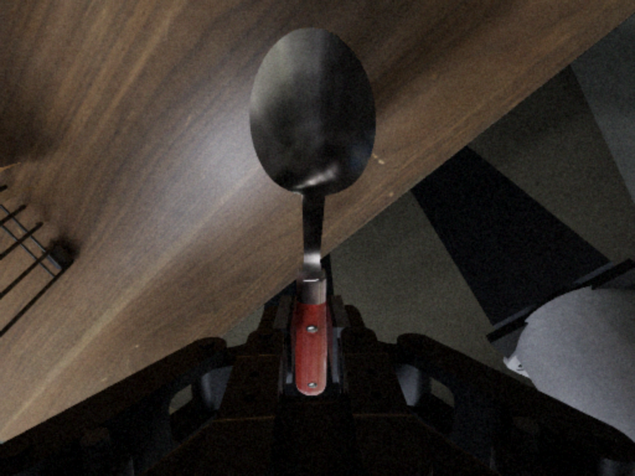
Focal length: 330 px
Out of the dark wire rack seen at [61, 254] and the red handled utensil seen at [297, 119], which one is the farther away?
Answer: the dark wire rack
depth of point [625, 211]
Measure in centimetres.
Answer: ~135.0 cm
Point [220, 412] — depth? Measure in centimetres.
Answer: ~6.8 cm
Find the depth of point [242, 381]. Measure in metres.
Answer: ~0.078 m
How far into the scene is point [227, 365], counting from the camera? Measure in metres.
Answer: ~0.102 m
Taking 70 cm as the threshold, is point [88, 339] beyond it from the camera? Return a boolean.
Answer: false
